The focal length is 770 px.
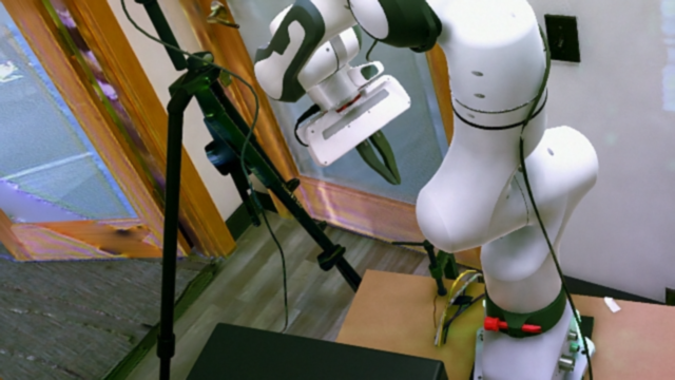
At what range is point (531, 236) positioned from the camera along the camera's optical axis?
3.483 feet

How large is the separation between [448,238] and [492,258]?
136mm

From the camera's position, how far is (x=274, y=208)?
2.92 m

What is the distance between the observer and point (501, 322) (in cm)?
113.1

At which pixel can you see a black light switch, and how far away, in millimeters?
[561, 30], 1622 millimeters

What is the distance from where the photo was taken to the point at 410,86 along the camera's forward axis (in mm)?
2047

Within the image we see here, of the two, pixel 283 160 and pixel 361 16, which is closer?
pixel 361 16

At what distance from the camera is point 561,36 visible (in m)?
1.63

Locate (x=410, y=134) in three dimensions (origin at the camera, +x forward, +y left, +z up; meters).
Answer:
(2.188, -0.208, 0.157)

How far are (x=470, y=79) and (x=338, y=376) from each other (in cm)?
36.5

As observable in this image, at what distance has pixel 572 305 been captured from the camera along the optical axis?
1.04 m

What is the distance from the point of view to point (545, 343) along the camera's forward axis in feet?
3.70

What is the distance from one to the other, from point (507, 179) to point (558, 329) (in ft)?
1.04

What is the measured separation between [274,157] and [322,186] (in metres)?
0.20

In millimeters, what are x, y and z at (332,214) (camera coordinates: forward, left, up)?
(2727, 17, -88)

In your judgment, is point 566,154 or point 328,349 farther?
point 566,154

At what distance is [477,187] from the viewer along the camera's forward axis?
95.4 centimetres

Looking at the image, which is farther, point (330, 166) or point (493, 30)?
point (330, 166)
